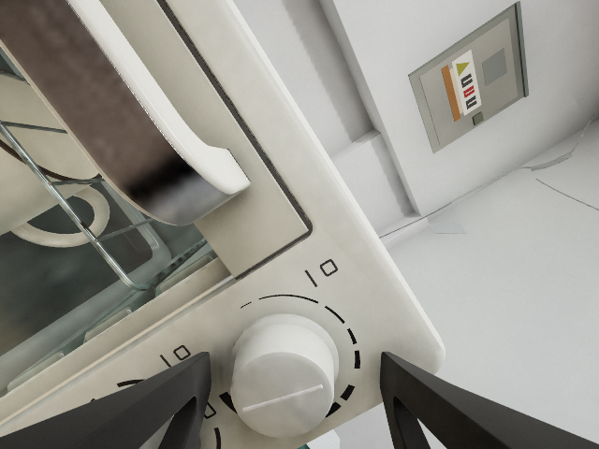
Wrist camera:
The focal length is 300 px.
Prompt: What depth does the camera see the point at x=269, y=1 at? Tell me briefly.
Response: Close to 1272 mm.

Prompt: Depth reading at the point at x=340, y=282? Tell me briefly.
Response: The camera is 101 mm from the point at x=340, y=282.

Prompt: Looking at this photo, would you say the point at x=410, y=354 is nearer to the camera than the point at x=502, y=373?
Response: yes

Prompt: Need depth of the point at x=388, y=335 from the camera. Tell me briefly.
Response: 105 mm.

Prompt: What distance is the point at x=332, y=159 from the camera at? Tell me briefly.
Response: Around 1667 mm.

Prompt: If I'm looking through this camera, how far away is the point at x=377, y=19? Tell me briefly.
Response: 1244 mm or so.

